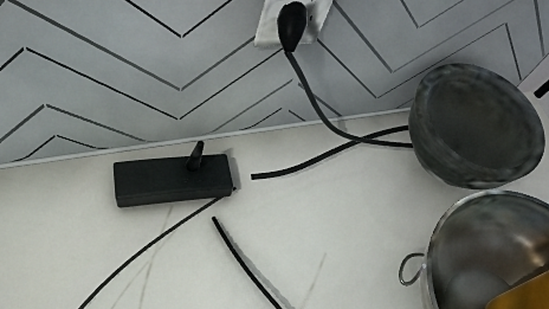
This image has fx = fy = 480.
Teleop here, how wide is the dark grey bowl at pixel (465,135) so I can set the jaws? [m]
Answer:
0.197 m
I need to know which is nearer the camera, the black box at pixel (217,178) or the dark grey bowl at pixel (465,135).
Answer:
the black box
